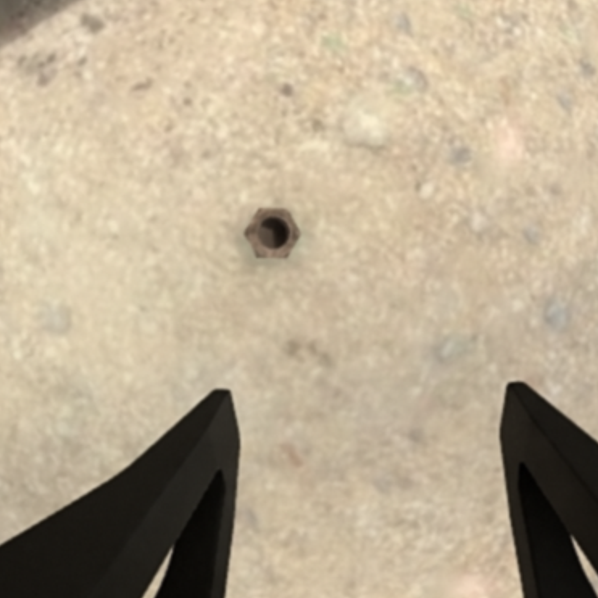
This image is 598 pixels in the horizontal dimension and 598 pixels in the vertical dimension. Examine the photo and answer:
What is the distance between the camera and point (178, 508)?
0.080 metres

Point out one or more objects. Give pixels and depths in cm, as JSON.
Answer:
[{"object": "lug nut", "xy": [261, 237], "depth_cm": 24.3}]

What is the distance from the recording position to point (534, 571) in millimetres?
89

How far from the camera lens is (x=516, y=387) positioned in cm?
10.1

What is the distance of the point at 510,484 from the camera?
103 millimetres

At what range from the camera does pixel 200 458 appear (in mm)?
90

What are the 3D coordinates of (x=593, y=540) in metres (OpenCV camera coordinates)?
(0.034, 0.031, 0.065)

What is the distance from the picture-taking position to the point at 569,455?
2.97 inches

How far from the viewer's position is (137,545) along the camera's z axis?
6.6 cm

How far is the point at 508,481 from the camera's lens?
10.4cm
